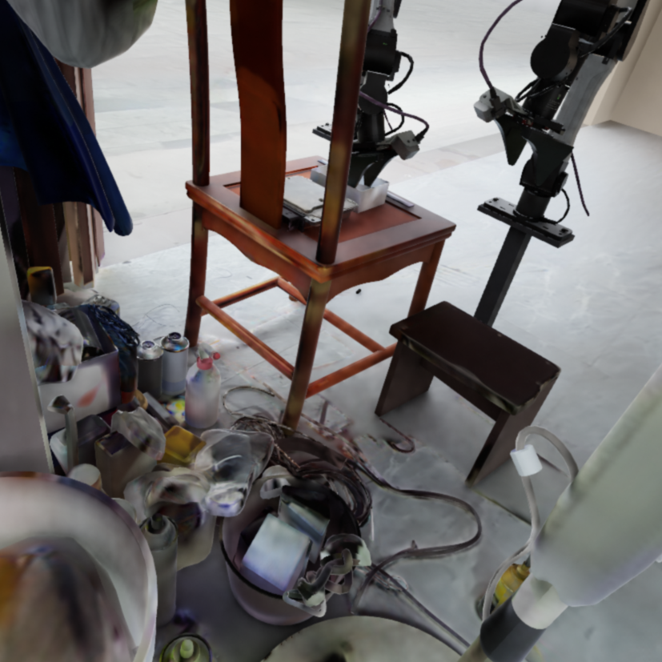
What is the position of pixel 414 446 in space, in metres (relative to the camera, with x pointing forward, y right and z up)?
(1.247, 0.188, -0.262)

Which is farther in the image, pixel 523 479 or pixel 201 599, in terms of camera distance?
pixel 201 599

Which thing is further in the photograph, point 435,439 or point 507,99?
point 435,439

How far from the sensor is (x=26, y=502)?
607 millimetres

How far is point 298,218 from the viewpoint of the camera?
41.83 inches

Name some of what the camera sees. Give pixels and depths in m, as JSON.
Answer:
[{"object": "translucent plastic bag", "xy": [220, 466], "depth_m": 0.920}, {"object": "wooden chair", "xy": [369, 249], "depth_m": 1.058}, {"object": "dark brown low stool", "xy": [469, 366], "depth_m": 1.110}]

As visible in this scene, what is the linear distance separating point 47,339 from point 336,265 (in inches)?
19.41

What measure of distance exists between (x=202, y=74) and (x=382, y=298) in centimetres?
92.5

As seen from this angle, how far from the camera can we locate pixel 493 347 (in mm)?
1185

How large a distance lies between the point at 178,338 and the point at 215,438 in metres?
0.286

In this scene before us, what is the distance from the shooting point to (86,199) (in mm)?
970

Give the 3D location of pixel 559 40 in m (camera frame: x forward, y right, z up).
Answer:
(0.854, 0.339, 0.430)

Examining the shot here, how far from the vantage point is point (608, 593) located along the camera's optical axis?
0.392m

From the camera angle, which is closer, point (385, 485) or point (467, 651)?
point (467, 651)

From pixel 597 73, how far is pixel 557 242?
1.075ft

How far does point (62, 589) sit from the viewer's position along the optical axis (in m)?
0.554

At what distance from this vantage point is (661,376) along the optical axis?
0.330 metres

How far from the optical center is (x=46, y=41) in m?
0.598
